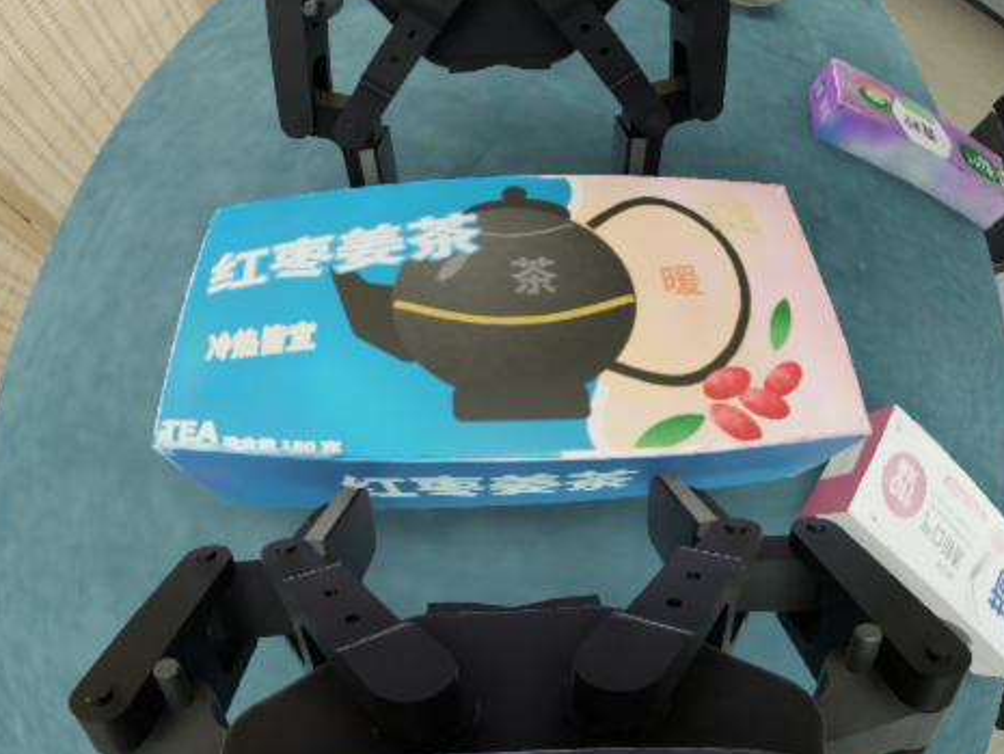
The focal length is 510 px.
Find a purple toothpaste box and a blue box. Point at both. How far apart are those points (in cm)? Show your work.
Purple toothpaste box: at (927, 154), depth ≈ 26.4 cm
Blue box: at (609, 333), depth ≈ 13.4 cm
Difference in the image plane ≈ 28.9 cm
Depth difference = 26.4 - 13.4 = 13.0 cm
Straight-line distance = sqrt(difference in the image plane^2 + depth difference^2) = sqrt(28.9^2 + 13.0^2) = 31.7 cm
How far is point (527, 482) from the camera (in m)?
0.138
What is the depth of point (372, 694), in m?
0.049
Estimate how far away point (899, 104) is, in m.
0.272
